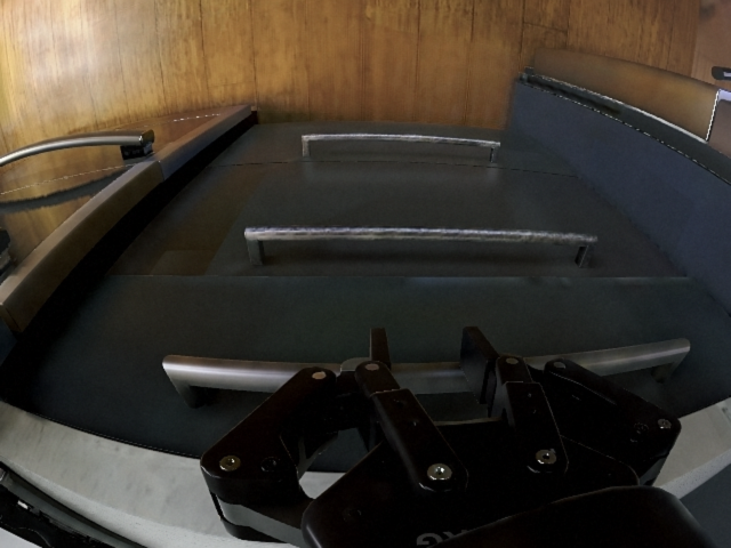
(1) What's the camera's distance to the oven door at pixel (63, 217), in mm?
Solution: 280 millimetres
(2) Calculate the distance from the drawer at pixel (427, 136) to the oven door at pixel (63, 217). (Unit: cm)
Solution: 52.9 centimetres
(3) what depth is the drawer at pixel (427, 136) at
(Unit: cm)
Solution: 53.6 centimetres
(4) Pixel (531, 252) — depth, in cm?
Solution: 33.1 centimetres
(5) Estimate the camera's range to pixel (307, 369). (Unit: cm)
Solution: 11.7 centimetres
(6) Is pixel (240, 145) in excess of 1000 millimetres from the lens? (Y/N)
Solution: N
